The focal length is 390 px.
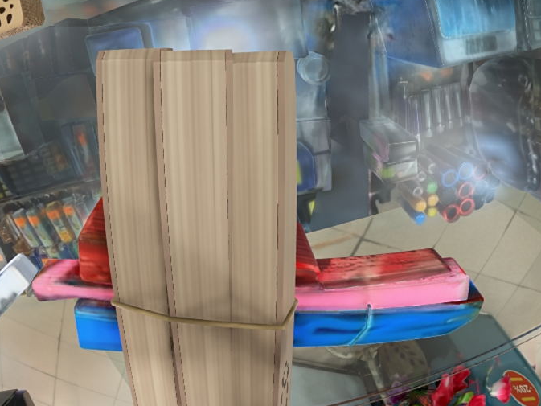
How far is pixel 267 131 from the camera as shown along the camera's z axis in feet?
0.34

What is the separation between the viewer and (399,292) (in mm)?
178

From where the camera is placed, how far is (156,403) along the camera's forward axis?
0.474 ft

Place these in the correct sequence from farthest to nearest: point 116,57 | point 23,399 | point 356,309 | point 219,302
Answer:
point 356,309, point 219,302, point 116,57, point 23,399

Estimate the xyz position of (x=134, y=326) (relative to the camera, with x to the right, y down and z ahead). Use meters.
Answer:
(-0.048, 0.046, 0.130)

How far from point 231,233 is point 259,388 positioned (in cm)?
6.3

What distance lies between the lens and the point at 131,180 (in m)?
0.11

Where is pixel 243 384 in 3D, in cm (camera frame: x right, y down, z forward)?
(-0.9, 6.9, 13.5)

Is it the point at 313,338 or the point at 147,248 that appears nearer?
the point at 147,248

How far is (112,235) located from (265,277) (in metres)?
0.05

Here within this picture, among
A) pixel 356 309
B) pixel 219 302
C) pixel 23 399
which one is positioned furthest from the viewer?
pixel 356 309

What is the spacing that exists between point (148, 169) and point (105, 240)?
57 mm

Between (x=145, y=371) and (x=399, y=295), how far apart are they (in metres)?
0.12

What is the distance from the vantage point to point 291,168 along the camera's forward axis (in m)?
0.11

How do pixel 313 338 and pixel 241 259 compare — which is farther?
pixel 313 338

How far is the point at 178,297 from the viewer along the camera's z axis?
0.395ft

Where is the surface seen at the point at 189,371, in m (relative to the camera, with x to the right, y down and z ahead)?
(-0.029, 0.063, 0.132)

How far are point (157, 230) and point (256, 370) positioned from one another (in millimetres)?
61

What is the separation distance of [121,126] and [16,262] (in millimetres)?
153

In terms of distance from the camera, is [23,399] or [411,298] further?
[411,298]

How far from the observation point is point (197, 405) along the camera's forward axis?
139 millimetres

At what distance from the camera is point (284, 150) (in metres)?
0.10

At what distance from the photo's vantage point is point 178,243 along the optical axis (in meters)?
0.11
